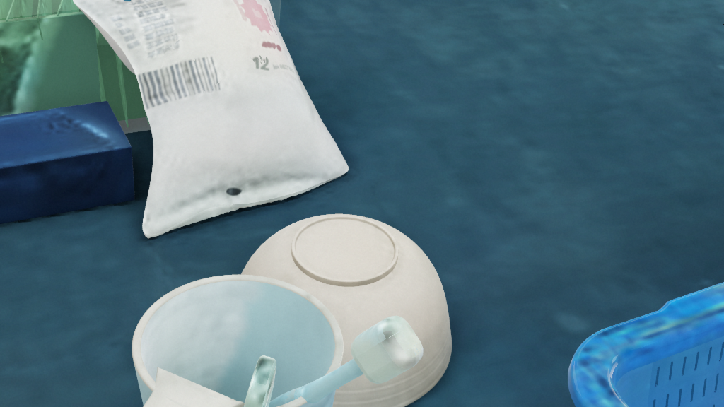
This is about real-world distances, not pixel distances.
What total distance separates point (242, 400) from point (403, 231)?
0.201 m

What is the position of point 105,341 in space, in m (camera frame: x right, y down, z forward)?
(-0.129, 0.069, 0.605)

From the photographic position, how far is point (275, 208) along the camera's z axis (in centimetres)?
70.6

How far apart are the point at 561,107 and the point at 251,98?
0.794 feet

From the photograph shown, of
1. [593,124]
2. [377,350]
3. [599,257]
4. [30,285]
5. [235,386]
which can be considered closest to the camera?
[377,350]

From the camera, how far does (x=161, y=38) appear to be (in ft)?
2.203

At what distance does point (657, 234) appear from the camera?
710mm

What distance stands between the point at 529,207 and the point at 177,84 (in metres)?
0.221

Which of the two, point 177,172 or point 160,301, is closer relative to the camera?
point 160,301

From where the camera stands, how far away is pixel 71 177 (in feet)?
2.214

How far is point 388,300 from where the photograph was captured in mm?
568

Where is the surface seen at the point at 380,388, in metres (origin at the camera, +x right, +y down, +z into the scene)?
(0.009, 0.087, 0.570)

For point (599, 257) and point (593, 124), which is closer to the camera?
point (599, 257)

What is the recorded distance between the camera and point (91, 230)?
0.677 meters

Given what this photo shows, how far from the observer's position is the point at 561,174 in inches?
29.73

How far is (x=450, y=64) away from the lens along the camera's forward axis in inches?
33.78

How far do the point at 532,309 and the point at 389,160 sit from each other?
15.4cm

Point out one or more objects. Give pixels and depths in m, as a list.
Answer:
- dark blue box (73, 196): 0.683 m
- white packet (252, 107): 0.684 m
